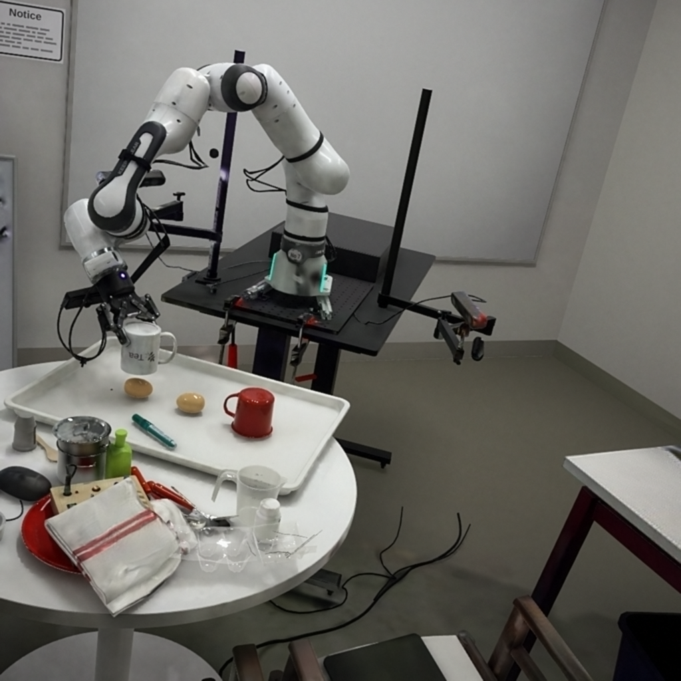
camera to the white printed mug at (134, 360) distance pls -> 1.78 m
Estimate the camera's range to the clear plastic packaging at (215, 541). -> 1.40 m
What is the depth value of the white towel at (124, 555)? -> 1.26 m
